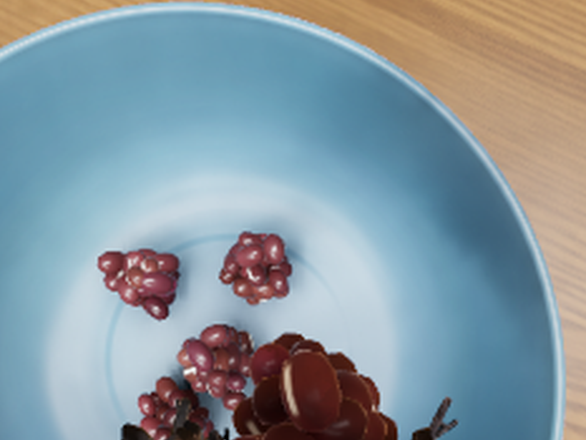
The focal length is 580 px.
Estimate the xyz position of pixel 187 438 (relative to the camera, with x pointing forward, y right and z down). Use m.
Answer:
(0.046, -0.008, 0.018)

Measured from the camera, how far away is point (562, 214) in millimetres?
230

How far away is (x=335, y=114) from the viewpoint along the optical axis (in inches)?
6.30

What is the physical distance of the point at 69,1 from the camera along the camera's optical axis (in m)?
0.259

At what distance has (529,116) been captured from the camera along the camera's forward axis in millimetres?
238

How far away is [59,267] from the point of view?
191 mm

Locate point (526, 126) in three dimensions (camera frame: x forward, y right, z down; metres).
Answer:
(0.238, 0.097, -0.036)

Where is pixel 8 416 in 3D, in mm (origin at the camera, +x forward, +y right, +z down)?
(176, -86, 61)

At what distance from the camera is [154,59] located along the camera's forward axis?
0.503ft

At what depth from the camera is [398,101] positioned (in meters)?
0.139

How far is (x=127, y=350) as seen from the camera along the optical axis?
0.189 m

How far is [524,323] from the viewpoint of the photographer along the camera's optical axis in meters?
0.131
